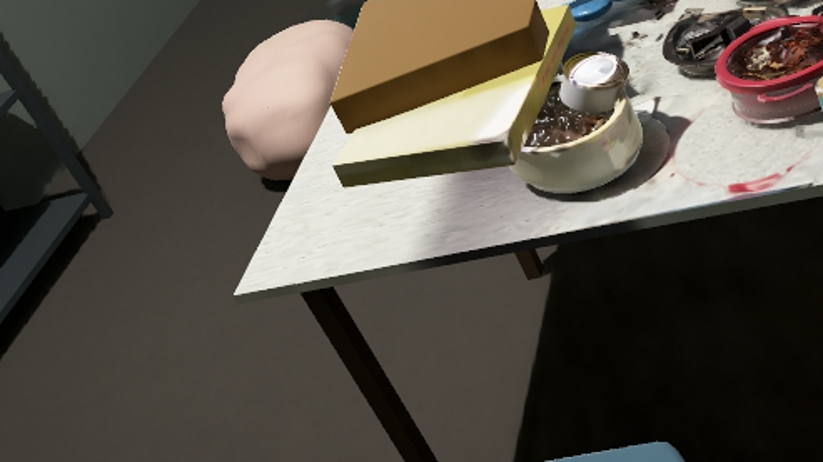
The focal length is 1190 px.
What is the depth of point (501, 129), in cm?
163.8
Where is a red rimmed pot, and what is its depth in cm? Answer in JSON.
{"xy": [790, 100], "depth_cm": 161.1}
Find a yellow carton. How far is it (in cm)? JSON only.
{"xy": [493, 130], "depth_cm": 164.2}
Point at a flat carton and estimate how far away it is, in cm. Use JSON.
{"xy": [391, 59], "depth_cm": 180.9}
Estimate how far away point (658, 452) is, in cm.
157.2
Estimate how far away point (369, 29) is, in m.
1.937
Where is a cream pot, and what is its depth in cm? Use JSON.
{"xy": [600, 160], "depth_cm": 165.2}
